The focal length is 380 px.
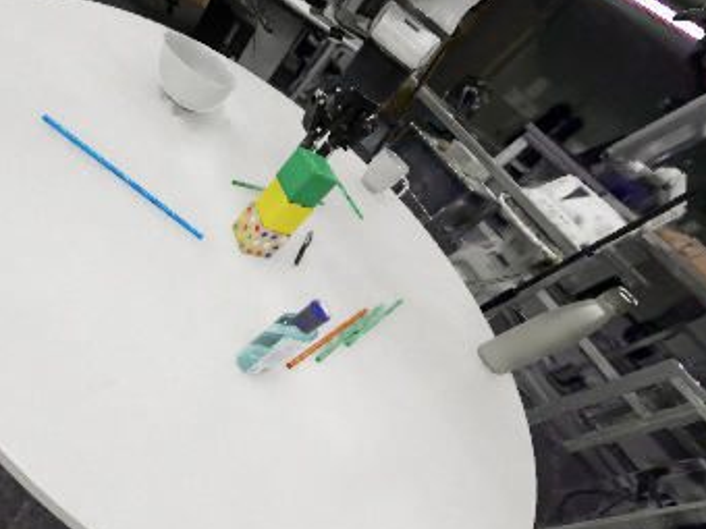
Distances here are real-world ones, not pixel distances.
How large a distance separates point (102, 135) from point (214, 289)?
27.0 centimetres

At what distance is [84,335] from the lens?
0.278 meters

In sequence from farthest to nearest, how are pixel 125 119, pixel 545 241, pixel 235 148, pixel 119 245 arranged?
1. pixel 545 241
2. pixel 235 148
3. pixel 125 119
4. pixel 119 245

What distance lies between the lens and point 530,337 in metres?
0.856

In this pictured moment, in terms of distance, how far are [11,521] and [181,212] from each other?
2.548 ft

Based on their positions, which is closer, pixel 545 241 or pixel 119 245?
pixel 119 245

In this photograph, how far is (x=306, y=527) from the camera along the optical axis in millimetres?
343

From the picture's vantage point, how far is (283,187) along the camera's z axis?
0.491 m

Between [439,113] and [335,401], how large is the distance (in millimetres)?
2089

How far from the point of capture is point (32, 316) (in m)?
0.251

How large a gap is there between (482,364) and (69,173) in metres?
0.830

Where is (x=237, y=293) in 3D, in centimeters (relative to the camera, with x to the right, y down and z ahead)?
(-15.2, 3.6, 46.6)

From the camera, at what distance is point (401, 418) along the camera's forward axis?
22.24 inches

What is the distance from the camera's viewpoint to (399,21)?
471mm

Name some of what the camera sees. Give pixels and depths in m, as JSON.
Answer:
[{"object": "patterned cube", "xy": [252, 239], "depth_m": 0.511}, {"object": "white bowl", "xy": [200, 81], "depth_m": 0.604}, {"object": "green cube", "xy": [310, 169], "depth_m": 0.468}, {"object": "silver metal bottle", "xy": [536, 335], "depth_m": 0.851}, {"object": "white mug", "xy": [374, 173], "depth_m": 1.089}, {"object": "teal bottle", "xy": [266, 351], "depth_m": 0.374}]

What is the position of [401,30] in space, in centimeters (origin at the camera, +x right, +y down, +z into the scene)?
(3.6, -25.2, 46.3)

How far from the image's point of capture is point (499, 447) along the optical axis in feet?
2.359

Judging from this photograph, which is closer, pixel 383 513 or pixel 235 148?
pixel 383 513
